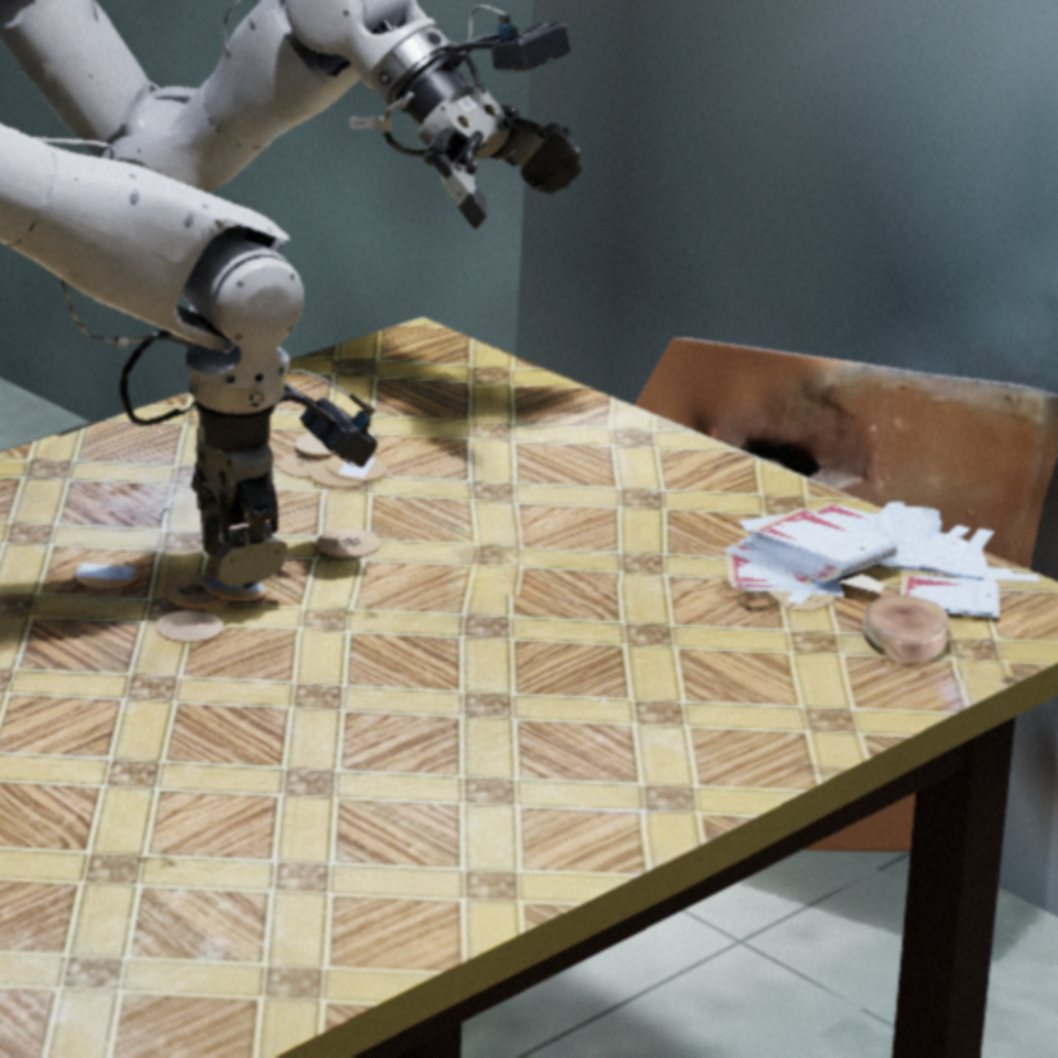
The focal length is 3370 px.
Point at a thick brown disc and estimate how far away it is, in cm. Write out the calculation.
Position in the image: (899, 619)
Opposite edges: (862, 628), (948, 628)
Size in the image = 948 - 862 = 86 px
Real size ~ 6.8 cm
Depth = focal length * real size / size in the image = 3370 * 6.8 / 86 = 266.5 cm
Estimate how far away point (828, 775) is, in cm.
248.2
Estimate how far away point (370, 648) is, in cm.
265.4
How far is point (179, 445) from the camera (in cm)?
301.1
